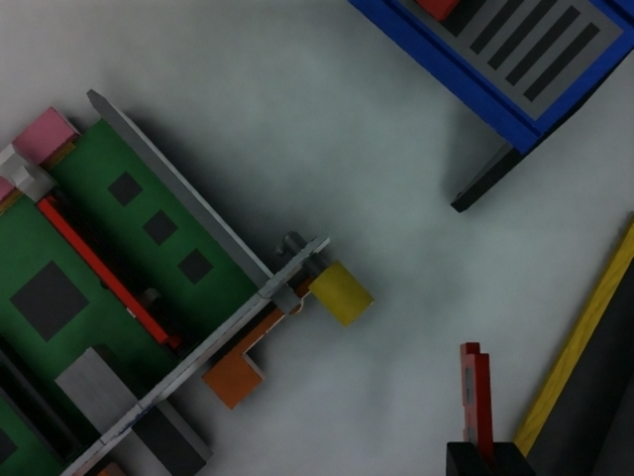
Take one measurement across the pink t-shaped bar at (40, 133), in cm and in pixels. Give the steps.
Physical size: about 1.5 cm
Endpoints: (31, 123), (58, 152)
Size in the image = sqrt((58 - 31)^2 + (152 - 123)^2) = 40 px
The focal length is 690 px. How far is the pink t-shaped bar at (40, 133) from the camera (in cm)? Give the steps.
Depth = focal length * physical size / size in the image = 690 * 1.5 / 40 = 25.9 cm
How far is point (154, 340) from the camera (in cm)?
25.6
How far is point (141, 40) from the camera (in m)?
0.273
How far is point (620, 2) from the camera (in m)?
0.156
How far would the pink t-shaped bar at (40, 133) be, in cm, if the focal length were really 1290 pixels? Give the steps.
Depth = focal length * physical size / size in the image = 1290 * 1.5 / 40 = 48.4 cm
